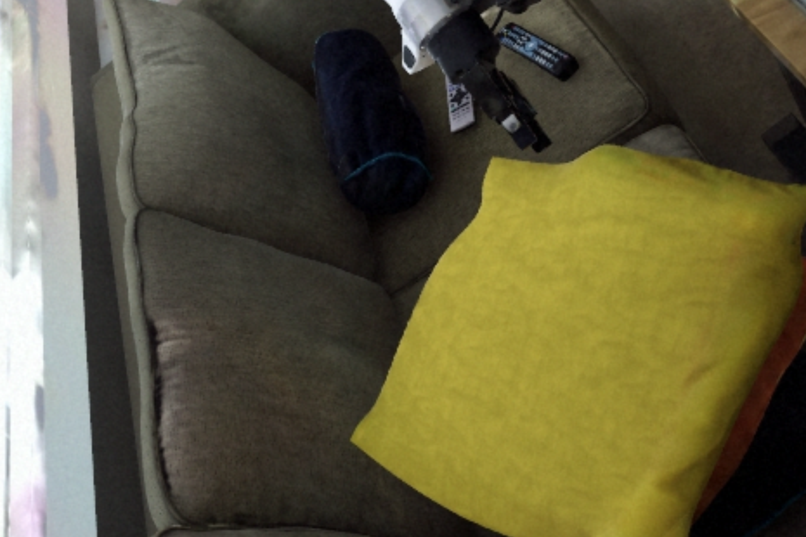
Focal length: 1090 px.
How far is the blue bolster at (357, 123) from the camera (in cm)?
203.5
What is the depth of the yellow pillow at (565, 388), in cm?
117.5
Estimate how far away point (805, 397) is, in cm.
126.1
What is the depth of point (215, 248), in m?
1.681
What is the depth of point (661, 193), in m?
1.133
